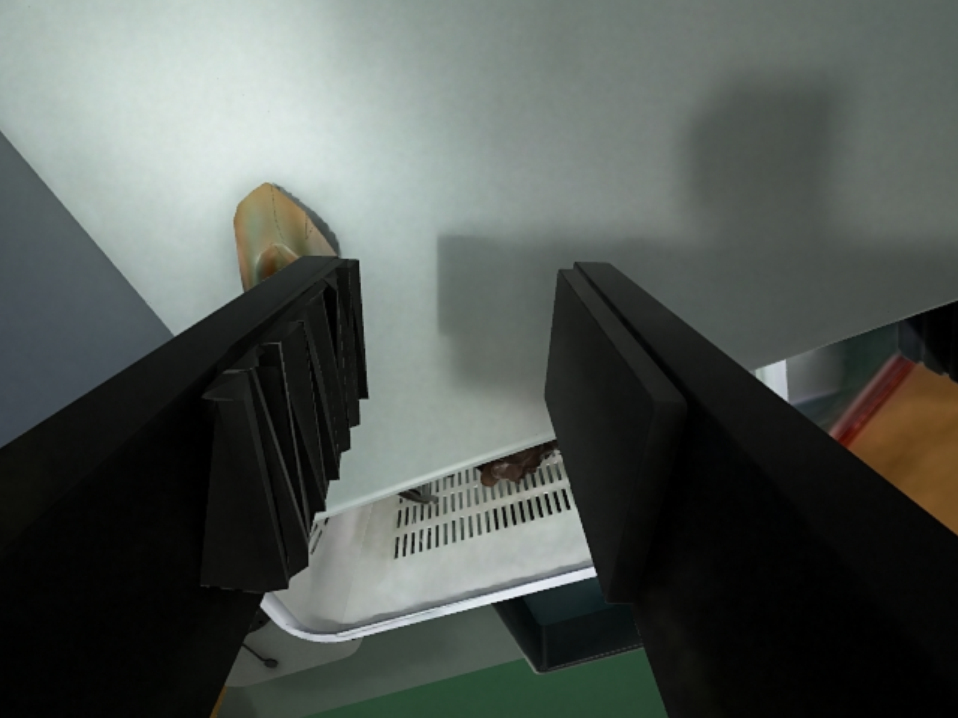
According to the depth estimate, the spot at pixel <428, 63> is 10.1 cm from the camera.
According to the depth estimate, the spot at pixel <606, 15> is 9.8 cm from the camera.
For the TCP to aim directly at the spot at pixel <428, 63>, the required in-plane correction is 0.6 cm left and 4.9 cm up.
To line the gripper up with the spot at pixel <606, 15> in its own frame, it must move 5.8 cm up.
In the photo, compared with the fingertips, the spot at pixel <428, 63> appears higher.
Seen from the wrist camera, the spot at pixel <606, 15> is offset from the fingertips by 3.4 cm right.
